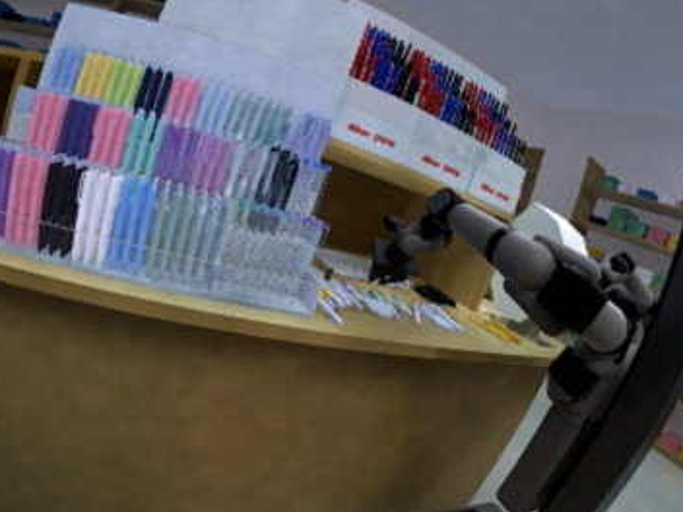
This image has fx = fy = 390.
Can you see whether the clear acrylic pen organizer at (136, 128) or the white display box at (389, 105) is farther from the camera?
the white display box

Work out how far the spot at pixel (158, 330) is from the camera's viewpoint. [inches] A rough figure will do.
~24 in

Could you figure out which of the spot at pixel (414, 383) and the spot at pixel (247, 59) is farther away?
the spot at pixel (414, 383)

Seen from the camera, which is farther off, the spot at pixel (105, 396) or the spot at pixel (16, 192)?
the spot at pixel (105, 396)

